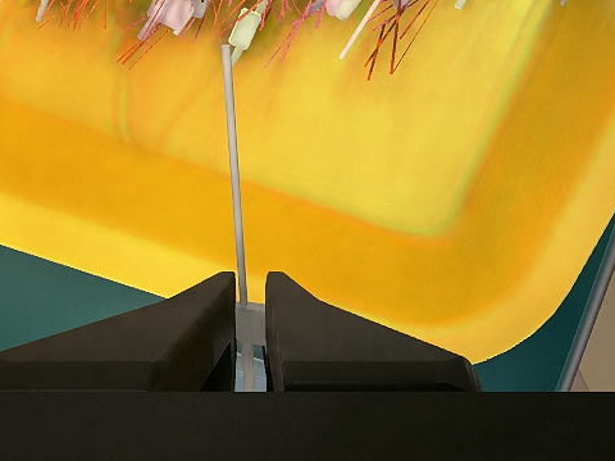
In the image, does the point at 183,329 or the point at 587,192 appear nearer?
the point at 183,329

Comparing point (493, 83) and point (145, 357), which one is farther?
point (493, 83)

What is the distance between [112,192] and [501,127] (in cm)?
9.7

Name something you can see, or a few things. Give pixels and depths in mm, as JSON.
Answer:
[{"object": "white connector", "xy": [245, 311], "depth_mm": 169}]

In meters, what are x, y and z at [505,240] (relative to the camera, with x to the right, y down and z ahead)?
(0.048, 0.002, 0.239)

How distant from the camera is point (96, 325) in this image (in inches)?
4.55

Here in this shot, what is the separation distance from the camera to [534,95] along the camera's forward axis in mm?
236

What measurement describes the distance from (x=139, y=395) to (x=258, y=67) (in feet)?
0.524

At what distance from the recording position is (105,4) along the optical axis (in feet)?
0.736

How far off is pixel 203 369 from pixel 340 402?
0.127 ft

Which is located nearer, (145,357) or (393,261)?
(145,357)

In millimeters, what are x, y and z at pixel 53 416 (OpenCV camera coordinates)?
(-23, 17, 90)

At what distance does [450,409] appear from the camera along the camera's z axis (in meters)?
0.091

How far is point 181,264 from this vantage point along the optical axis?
22.9 centimetres

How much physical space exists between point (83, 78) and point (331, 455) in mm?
175

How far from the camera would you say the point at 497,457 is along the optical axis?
0.086 metres

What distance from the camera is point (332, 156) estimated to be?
252mm

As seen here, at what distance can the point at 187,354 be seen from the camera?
11.3cm
